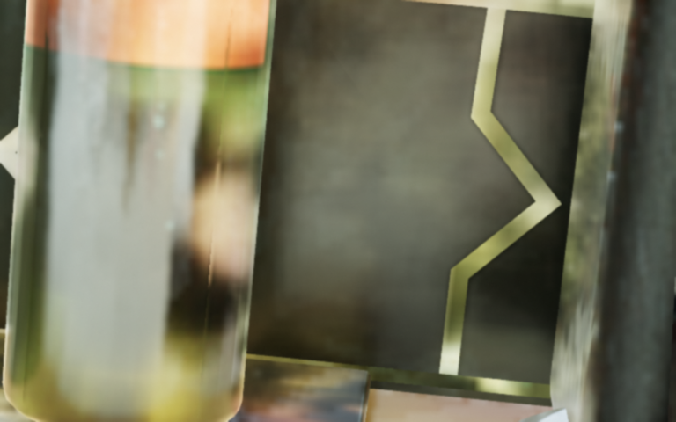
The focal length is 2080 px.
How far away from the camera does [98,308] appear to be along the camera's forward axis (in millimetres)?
486

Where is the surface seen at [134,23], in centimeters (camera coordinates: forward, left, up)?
(47.3, 4.6, 4.3)

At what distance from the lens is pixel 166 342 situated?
48.9 cm

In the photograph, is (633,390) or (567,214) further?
(567,214)

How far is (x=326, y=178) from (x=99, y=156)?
0.108 meters

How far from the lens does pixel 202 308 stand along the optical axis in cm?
49.2

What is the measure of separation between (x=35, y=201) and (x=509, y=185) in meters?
0.144

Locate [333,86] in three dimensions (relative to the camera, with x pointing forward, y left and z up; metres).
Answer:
(0.569, 0.001, 0.034)

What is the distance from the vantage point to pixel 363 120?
570mm

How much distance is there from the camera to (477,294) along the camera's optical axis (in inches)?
22.73

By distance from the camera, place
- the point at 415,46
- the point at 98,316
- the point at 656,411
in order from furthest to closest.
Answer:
the point at 415,46
the point at 98,316
the point at 656,411

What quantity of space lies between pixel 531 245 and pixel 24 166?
15.2cm

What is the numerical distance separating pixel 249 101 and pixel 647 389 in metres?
0.125

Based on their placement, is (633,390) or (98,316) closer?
(633,390)

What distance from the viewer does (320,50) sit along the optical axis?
56.7 centimetres

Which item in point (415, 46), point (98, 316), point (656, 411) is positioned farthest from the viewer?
point (415, 46)

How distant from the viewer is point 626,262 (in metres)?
0.425

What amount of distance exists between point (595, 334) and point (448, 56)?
14.9cm

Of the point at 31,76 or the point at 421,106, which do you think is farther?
the point at 421,106

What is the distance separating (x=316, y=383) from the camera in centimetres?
56.0

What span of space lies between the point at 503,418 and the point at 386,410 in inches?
1.26

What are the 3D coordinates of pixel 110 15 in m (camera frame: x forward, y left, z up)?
(0.473, 0.052, 0.045)

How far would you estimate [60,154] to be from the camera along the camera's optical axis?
484 millimetres
